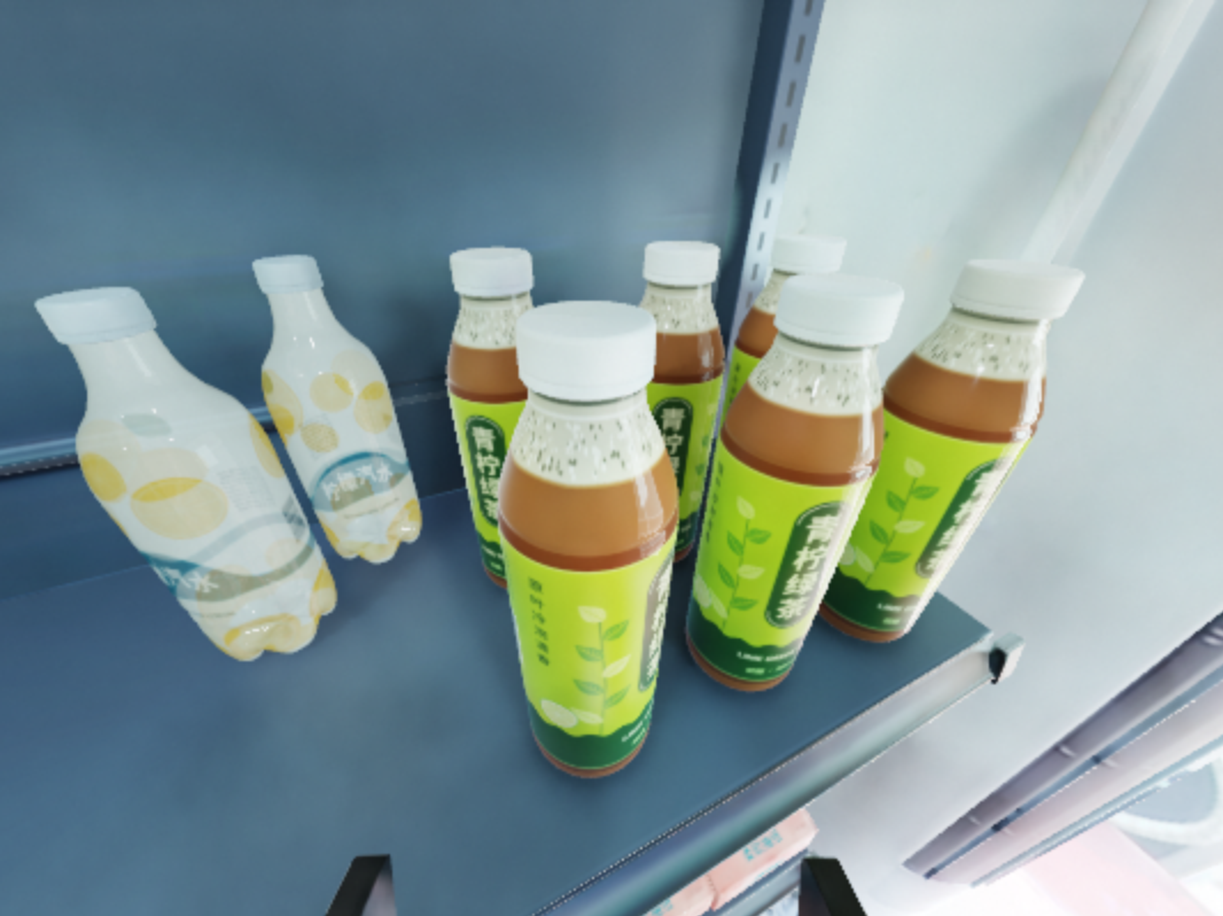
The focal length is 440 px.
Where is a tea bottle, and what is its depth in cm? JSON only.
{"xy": [579, 476], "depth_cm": 12.1}
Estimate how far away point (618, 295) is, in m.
0.38
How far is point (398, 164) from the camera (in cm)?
27.8
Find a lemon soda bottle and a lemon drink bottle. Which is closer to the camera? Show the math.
Lemon soda bottle: pixel (242, 552), depth ≈ 21.7 cm
Lemon drink bottle: pixel (352, 435), depth ≈ 26.7 cm
Compare the depths: 21.7 < 26.7
Closer: lemon soda bottle
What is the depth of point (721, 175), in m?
0.37
